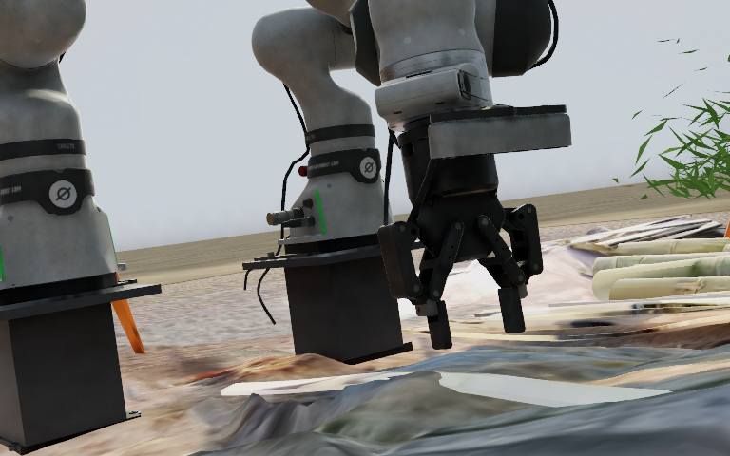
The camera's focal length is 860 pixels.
Can you tell how far the pale strip at (500, 389) is from the camera?
673 mm.
What is the depth value of pixel (316, 295)?
1406 mm.
What is the depth value of pixel (54, 351)?
1088 mm.
How far away from the viewer does pixel (414, 186) sit?
687 mm.
The pale strip at (500, 389) is how far from pixel (349, 259)?
673 mm.
Please compare pixel (349, 259) and pixel (539, 142) and say which is nearer to the camera.
Pixel (539, 142).
Give the depth of pixel (343, 118) relative to the camera.
1379 mm.
please estimate depth for pixel (443, 84)
620 mm.
